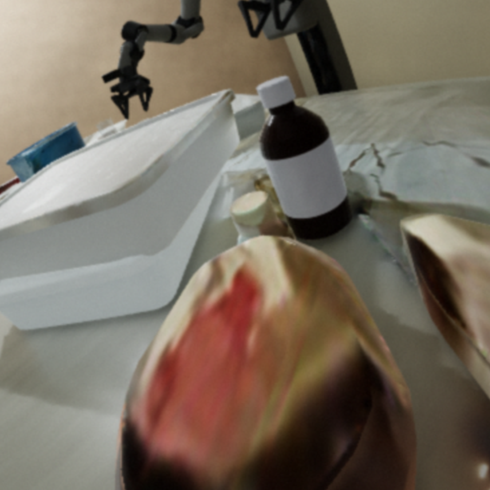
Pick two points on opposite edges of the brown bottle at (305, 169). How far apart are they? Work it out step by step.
Real size ≈ 6.3 cm
Edges: (272, 182), (337, 157)
Apparent size = √((337 − 272)² + (182 − 157)²) = 70 px
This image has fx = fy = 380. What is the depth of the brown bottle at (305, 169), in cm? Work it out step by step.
Distance from the camera = focal length × real size ÷ apparent size = 380 × 6.3 ÷ 70 = 34.2 cm
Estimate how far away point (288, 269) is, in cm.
19.0
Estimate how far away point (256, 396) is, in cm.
13.0
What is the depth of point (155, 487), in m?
0.109
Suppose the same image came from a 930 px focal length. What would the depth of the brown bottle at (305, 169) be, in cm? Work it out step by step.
Distance from the camera = focal length × real size ÷ apparent size = 930 × 6.3 ÷ 70 = 83.7 cm
